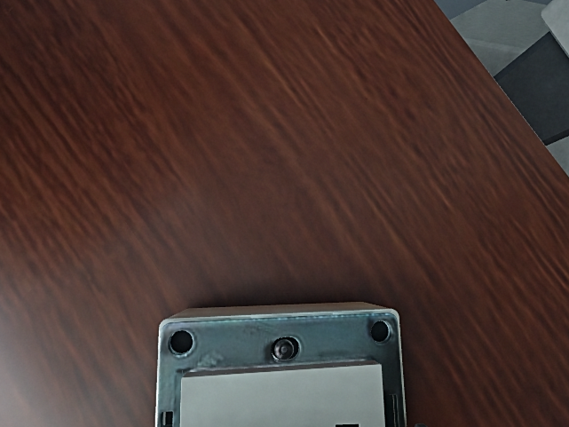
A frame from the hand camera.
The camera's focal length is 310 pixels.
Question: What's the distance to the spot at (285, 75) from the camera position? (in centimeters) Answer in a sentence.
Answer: Seen from the camera, the spot at (285, 75) lies at a depth of 16.4 centimeters.

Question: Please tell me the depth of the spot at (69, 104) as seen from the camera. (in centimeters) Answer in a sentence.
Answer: The spot at (69, 104) has a depth from the camera of 15.0 centimeters.

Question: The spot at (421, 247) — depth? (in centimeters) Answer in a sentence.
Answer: The depth of the spot at (421, 247) is 15.3 centimeters.

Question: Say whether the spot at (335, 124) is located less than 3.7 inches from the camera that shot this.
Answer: nope

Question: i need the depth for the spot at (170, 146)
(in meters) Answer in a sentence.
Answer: The spot at (170, 146) appears at a camera distance of 0.151 meters.

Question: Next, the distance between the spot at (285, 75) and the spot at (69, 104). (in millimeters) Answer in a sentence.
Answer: As the crow flies, the spot at (285, 75) to the spot at (69, 104) is 104 millimeters.

